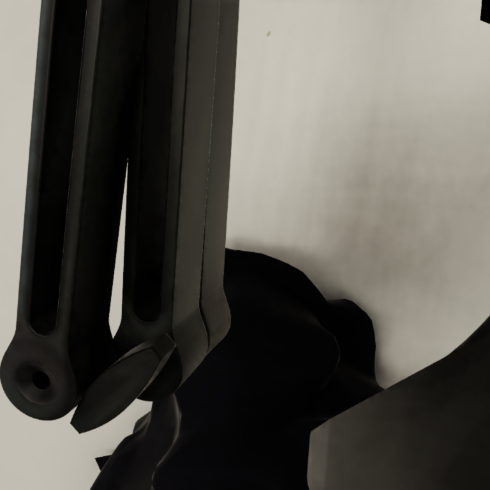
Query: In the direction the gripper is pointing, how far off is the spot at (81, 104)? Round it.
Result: around 2 inches
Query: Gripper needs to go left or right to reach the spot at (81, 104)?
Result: left
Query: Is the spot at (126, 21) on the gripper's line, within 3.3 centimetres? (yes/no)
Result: no
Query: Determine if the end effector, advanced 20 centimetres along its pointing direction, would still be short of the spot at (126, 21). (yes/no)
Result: no
